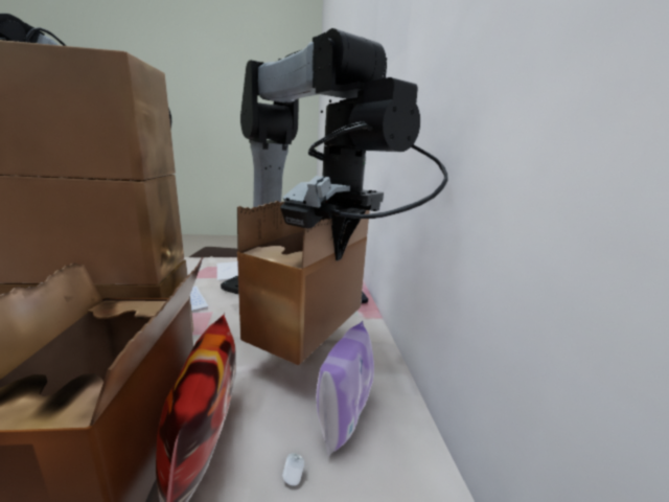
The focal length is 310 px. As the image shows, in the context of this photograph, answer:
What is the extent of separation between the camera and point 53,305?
1.079 ft

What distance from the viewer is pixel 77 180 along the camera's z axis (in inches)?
15.17

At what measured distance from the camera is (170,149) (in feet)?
1.558

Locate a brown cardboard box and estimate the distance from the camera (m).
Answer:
[301,304], 0.396 m

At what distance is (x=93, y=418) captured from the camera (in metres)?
0.222

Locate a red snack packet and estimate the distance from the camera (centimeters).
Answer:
[178, 456], 25.7 centimeters

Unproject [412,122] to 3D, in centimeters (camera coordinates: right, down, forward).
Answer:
(8.5, -13.9, 34.1)

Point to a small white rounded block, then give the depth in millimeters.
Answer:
[294,466], 329 millimeters

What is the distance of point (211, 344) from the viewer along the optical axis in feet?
1.231

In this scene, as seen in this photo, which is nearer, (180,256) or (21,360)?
(21,360)

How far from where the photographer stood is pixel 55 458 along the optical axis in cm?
22.6

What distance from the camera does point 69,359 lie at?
34.4cm

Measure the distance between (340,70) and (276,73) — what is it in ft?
0.597

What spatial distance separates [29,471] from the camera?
0.227 meters

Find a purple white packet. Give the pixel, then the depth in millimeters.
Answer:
(348, 382), 349 millimeters

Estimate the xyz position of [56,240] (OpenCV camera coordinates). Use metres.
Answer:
(-0.359, -0.014, 0.405)

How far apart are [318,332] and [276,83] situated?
1.284 ft

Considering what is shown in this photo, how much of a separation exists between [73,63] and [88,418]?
14.52 inches

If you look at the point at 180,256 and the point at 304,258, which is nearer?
the point at 304,258

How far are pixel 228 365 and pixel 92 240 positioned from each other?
0.803 ft
